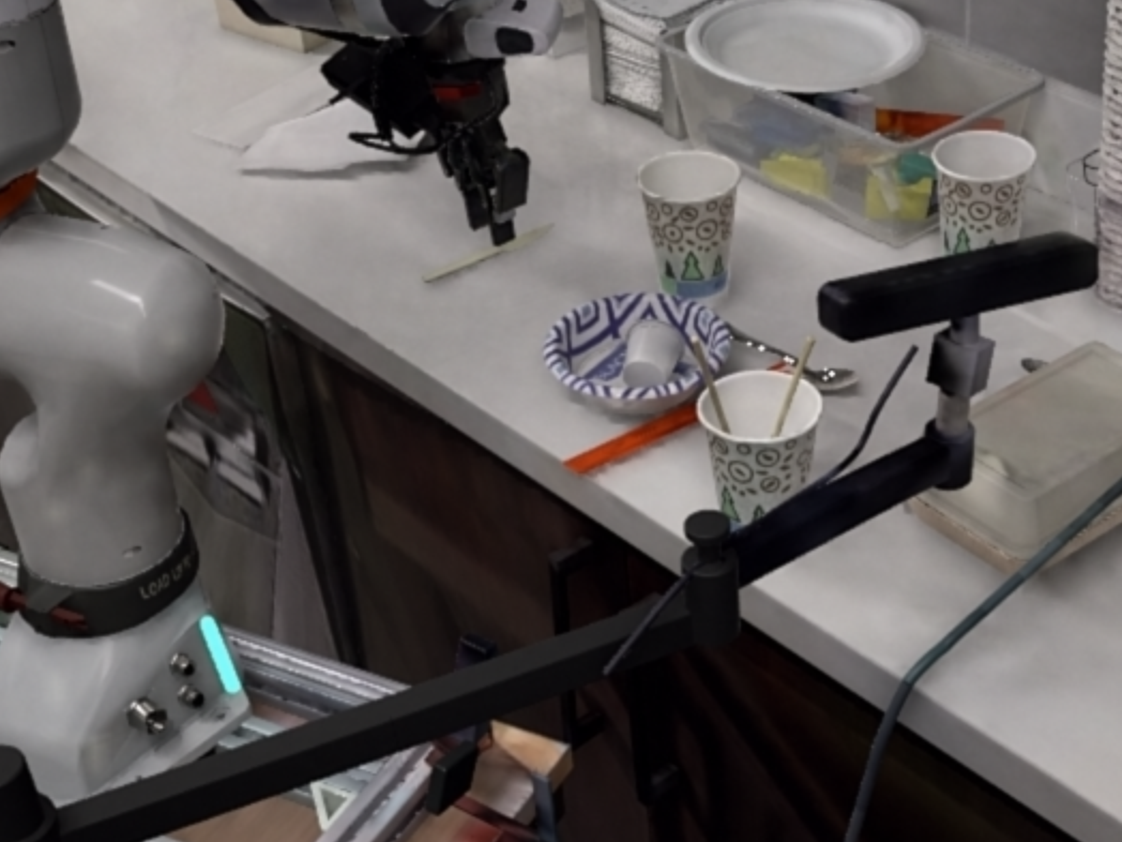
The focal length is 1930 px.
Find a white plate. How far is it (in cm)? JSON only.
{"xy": [812, 52], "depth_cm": 183.1}
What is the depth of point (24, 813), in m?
0.93
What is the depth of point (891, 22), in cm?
185.0
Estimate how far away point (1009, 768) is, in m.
1.26
